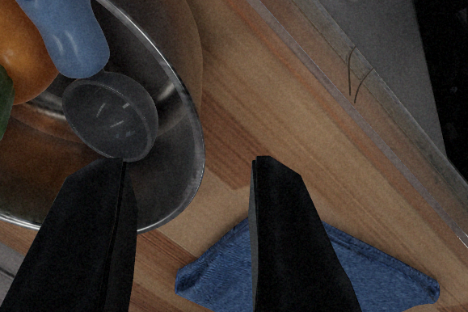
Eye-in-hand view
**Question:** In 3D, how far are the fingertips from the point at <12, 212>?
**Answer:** Approximately 91 mm.

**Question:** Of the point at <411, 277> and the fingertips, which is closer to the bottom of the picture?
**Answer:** The point at <411, 277>.

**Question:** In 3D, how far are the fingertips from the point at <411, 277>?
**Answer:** Approximately 162 mm.

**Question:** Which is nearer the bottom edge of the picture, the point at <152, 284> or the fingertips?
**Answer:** The point at <152, 284>.

